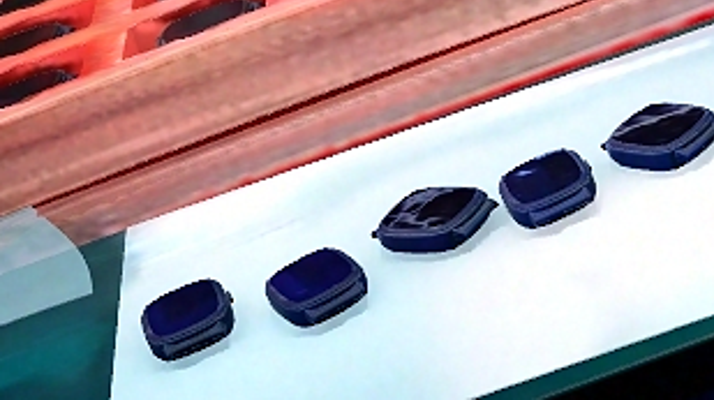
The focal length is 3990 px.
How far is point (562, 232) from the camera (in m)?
1.829
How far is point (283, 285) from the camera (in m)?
1.843
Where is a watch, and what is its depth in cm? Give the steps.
Location: (181, 336)
Edges: (145, 338), (233, 299)
Size in the image = √((233 - 145)² + (338 - 299)²) = 96 px
True size ≈ 4.5 cm
Distance = focal length × true size / size in the image = 3990 × 4.5 / 96 = 187.0 cm
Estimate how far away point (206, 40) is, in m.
1.970
